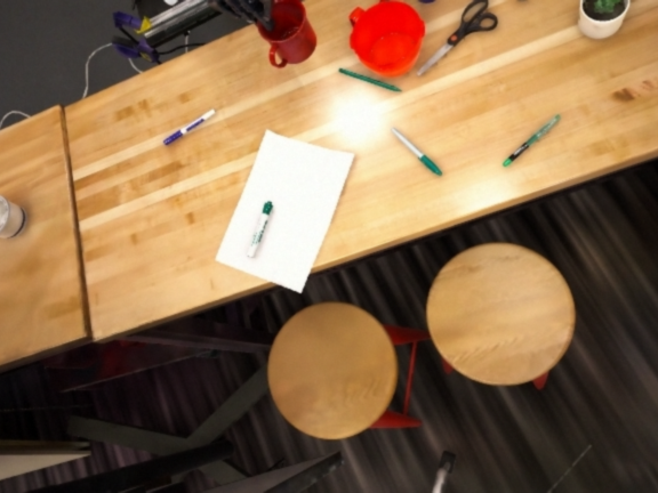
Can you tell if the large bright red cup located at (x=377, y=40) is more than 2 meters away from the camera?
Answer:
no
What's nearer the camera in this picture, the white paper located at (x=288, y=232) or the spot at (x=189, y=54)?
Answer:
white paper located at (x=288, y=232)
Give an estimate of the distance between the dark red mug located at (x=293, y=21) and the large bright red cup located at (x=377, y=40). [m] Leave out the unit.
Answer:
0.204
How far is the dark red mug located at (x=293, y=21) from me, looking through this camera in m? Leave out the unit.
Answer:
1.008
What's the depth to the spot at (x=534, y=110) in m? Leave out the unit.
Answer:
1.000
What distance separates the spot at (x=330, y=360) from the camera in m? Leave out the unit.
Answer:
1.337
